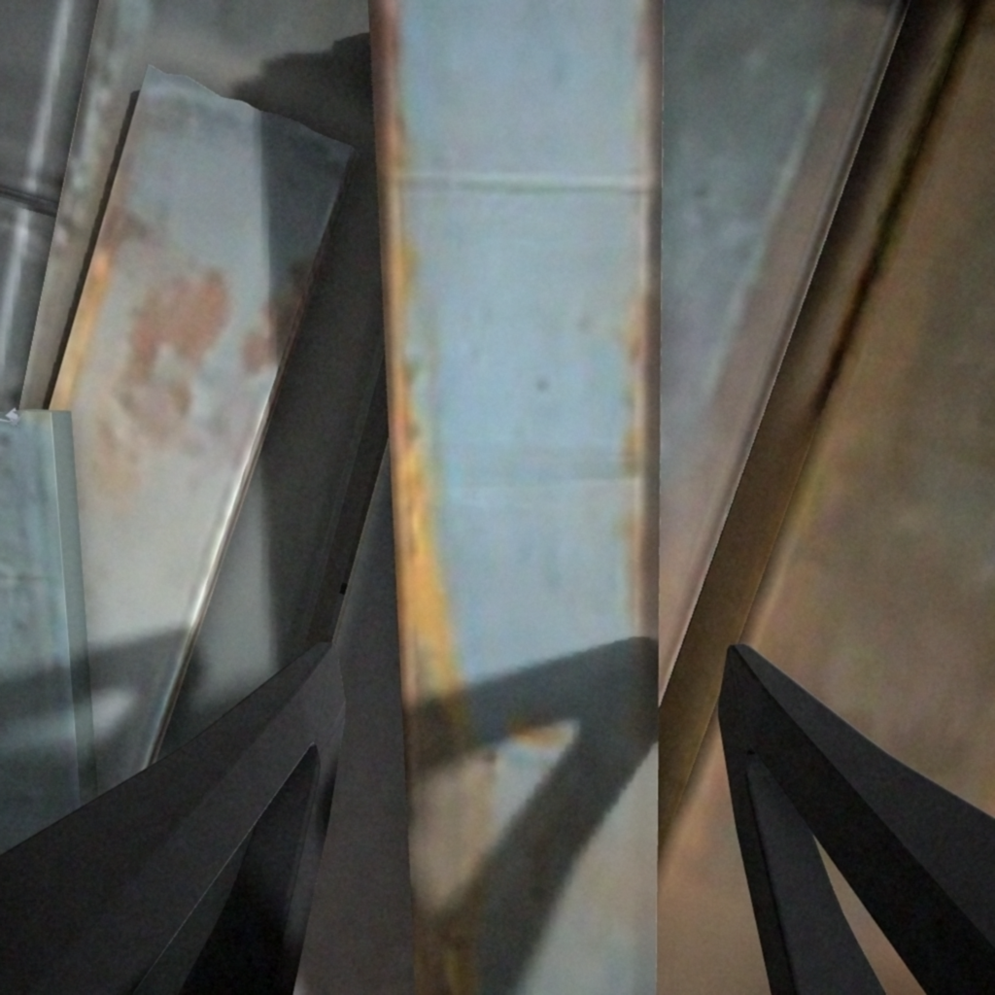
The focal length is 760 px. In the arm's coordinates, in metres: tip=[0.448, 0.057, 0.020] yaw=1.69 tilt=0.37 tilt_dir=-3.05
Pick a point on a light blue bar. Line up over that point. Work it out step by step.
Light blue bar: at (497, 250)
Where the gripper would land: (529, 653)
Error right in the image: about -0.004 m
Error up in the image: about 0.064 m
Image right, in the arm's axes = (cos(yaw), sin(yaw)) = (cos(1.69), sin(1.69)) = (-0.119, 0.993)
Image up, in the arm's axes = (-sin(yaw), cos(yaw)) = (-0.993, -0.119)
Move = error right * image right + error up * image up = -0.004 * (-0.119, 0.993) + 0.064 * (-0.993, -0.119) = (-0.063, -0.012) m
New position = tip + move = (0.448, 0.057) + (-0.063, -0.012) = (0.385, 0.045) m
Length of the move = sqrt((-0.063)^2 + (-0.012)^2) = 0.064 m
Lined up before the move (within 0.02 m)? 0.064 >= 0.02, so no
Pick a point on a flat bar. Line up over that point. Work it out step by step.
Flat bar: at (151, 401)
Where the gripper would land: (529, 653)
Error right in the image: about -0.074 m
Error up in the image: about 0.041 m
Image right, in the arm's axes = (cos(yaw), sin(yaw)) = (cos(1.69), sin(1.69)) = (-0.119, 0.993)
Image up, in the arm's axes = (-sin(yaw), cos(yaw)) = (-0.993, -0.119)
Move = error right * image right + error up * image up = -0.074 * (-0.119, 0.993) + 0.041 * (-0.993, -0.119) = (-0.032, -0.078) m
New position = tip + move = (0.448, 0.057) + (-0.032, -0.078) = (0.416, -0.021) m
Length of the move = sqrt((-0.032)^2 + (-0.078)^2) = 0.084 m
Lined up before the move (within 0.02 m)? 0.084 >= 0.02, so no
